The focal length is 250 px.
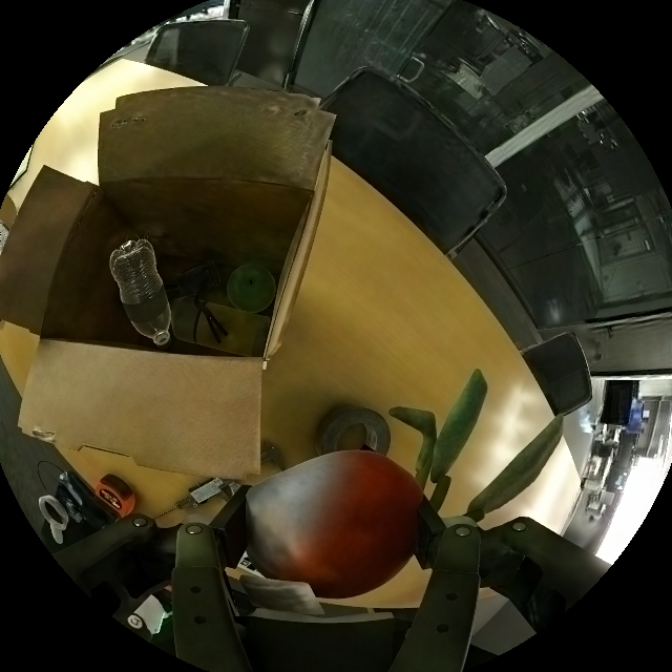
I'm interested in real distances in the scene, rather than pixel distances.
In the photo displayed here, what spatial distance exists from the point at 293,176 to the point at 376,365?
35.3cm

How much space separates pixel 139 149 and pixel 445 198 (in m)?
0.588

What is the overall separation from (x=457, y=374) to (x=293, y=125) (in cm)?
55.3

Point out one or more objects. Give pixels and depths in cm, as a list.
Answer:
- dark green round toy [253,291]: 33.1 cm
- empty water bottle [145,314]: 25.0 cm
- grey metal caliper [200,489]: 32.6 cm
- plush radish [332,511]: 6.8 cm

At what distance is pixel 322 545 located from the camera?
0.060 meters

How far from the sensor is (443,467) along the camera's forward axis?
0.386 ft

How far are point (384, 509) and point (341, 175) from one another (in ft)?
1.930

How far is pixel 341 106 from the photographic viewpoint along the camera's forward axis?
40.2 cm

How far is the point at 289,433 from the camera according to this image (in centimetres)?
39.9

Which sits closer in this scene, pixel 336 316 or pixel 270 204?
pixel 270 204

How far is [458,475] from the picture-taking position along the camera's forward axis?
0.505 m

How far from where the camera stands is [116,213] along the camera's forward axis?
183 mm

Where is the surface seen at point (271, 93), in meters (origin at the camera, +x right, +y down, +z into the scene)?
(-0.055, -0.205, 0.133)

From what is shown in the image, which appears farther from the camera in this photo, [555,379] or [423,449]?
[555,379]

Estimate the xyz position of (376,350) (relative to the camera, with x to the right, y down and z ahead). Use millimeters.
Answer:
(76, 27, 462)

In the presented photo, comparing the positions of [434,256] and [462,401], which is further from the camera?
[434,256]

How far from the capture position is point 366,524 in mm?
64

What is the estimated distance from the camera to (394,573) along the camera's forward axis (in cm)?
6.1
